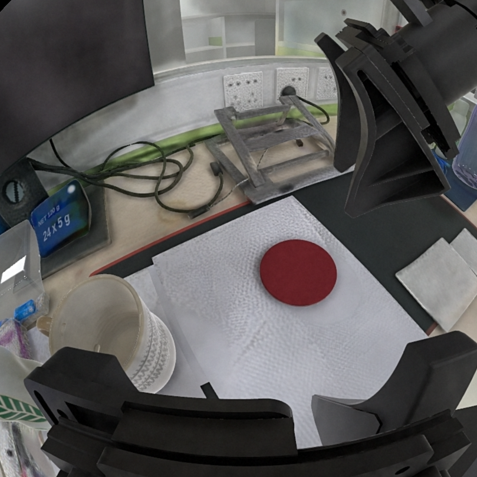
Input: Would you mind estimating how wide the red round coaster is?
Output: approx. 8.5 centimetres
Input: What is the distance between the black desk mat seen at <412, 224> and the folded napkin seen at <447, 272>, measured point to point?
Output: approx. 9.4 centimetres
